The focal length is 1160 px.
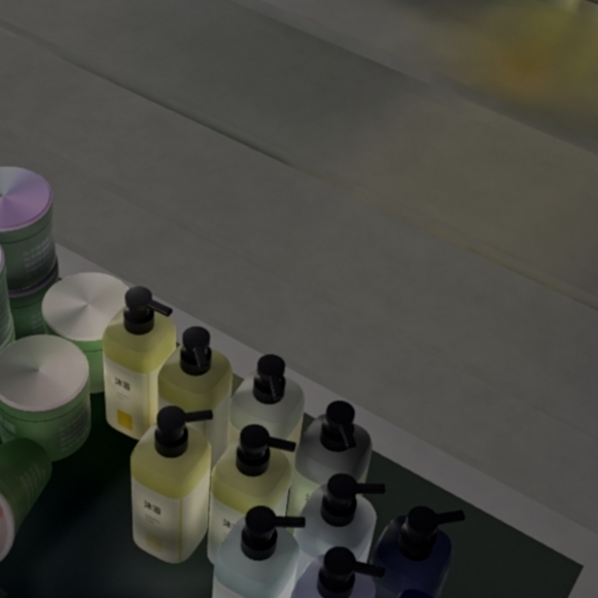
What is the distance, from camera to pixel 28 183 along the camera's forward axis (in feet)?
3.86

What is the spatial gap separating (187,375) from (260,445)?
0.426ft

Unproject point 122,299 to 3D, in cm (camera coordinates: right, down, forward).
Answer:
(-18.3, 0.0, 120.8)

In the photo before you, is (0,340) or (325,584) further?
(0,340)

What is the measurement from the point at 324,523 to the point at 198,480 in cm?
12.5

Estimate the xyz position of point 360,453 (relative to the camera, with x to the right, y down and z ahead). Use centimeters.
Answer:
(5.5, 13.8, 104.4)

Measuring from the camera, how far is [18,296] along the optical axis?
3.948 feet

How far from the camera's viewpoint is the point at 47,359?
1145 millimetres

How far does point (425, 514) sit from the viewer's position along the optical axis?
3.132 feet

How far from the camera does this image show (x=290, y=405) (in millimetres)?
1073

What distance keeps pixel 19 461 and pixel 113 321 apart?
0.16 meters

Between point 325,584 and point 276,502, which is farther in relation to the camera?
point 276,502

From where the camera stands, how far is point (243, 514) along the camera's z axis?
1023 millimetres

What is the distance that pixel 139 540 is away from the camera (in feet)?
3.63

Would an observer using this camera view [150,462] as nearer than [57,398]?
Yes

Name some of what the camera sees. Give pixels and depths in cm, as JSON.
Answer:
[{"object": "green jar", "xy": [40, 377], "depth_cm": 113.0}]

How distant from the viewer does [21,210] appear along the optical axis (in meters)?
1.15

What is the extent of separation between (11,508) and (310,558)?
26.6 cm
